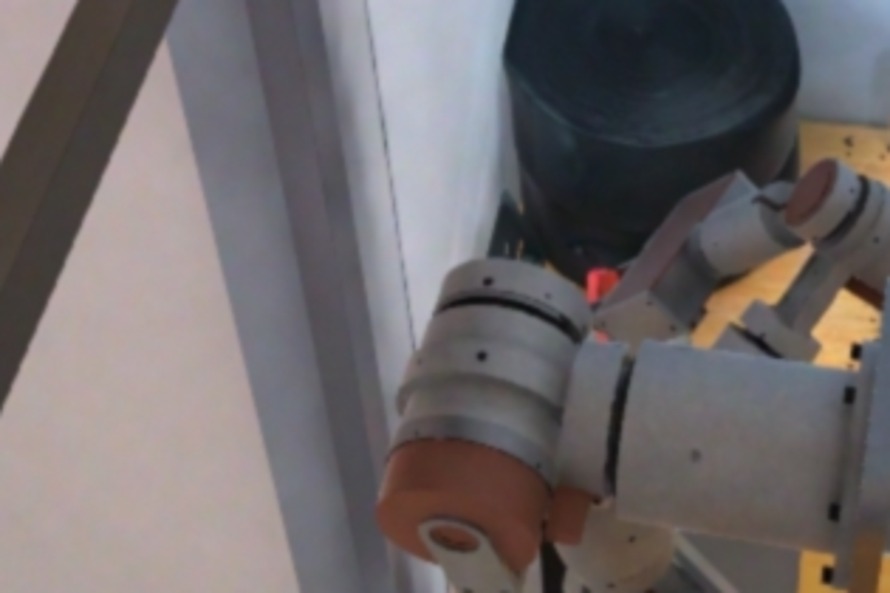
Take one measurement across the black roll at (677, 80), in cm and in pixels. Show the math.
True span: about 26.5 cm
Endpoints: (511, 104), (802, 63)
Apparent span = sqrt((802 - 511)^2 + (104 - 63)^2) = 294 px
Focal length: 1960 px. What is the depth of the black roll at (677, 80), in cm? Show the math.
Distance = focal length * true span / apparent span = 1960 * 26.5 / 294 = 176.7 cm
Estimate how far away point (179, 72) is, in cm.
133.6
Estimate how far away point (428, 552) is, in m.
1.106
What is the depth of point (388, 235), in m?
1.421
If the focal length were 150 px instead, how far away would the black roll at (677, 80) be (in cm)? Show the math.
Distance = focal length * true span / apparent span = 150 * 26.5 / 294 = 13.5 cm
